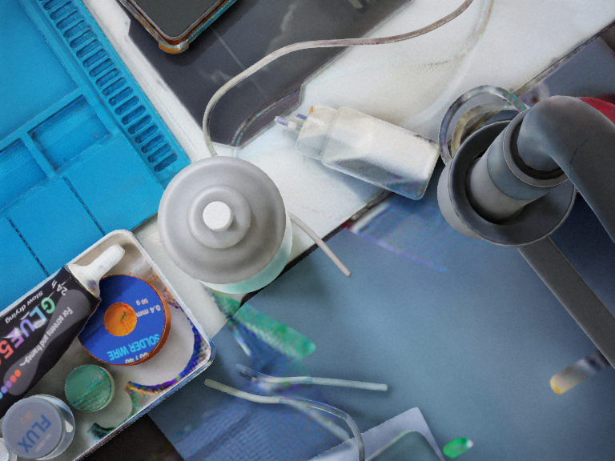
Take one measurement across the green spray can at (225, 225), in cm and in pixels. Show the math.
Physical span ≈ 6.6 cm
Endpoints: (194, 278), (260, 168)
Span in pixels = √((260 - 194)² + (278 - 168)²) = 128 px
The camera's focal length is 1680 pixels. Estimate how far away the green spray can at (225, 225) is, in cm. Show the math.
Distance = focal length · physical span / span in pixels = 1680 · 6.6 / 128 = 86.6 cm
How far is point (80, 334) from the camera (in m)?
0.996
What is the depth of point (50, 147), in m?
1.035
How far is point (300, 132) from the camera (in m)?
1.022
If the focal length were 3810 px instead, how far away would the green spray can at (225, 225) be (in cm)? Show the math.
Distance = focal length · physical span / span in pixels = 3810 · 6.6 / 128 = 196.5 cm
